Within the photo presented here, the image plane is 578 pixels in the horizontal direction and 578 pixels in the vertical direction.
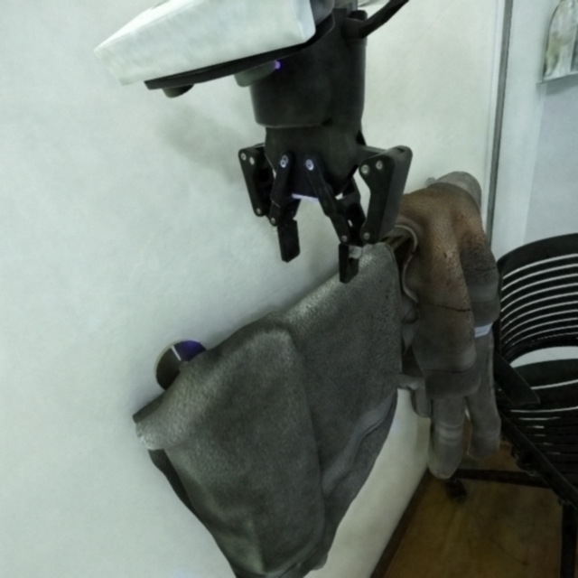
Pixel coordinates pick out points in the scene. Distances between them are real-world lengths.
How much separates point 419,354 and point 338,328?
0.249 metres

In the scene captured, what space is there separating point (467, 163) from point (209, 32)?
2.809ft

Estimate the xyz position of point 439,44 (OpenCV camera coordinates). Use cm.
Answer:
(28.3, -46.0, 53.6)

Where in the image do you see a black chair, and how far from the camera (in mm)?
(565, 433), 741 mm

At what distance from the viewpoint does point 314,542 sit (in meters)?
0.324

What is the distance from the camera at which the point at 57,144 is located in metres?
0.202

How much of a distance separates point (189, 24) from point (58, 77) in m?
0.164

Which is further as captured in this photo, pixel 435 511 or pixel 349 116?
pixel 435 511

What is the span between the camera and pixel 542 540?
0.904m

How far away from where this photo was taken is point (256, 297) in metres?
0.351

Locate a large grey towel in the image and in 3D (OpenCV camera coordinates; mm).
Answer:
(320, 405), at (37, 140, 342)

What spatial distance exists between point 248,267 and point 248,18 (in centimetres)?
25.7

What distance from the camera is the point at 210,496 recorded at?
0.249 meters

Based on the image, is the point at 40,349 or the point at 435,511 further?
the point at 435,511

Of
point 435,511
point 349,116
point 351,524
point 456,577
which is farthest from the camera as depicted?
point 435,511

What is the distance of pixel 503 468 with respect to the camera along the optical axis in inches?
43.12

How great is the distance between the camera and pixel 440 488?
109.0cm

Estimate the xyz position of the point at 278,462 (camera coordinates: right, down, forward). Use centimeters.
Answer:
(-1.0, 16.3, 26.8)

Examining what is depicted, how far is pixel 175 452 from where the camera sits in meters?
0.241
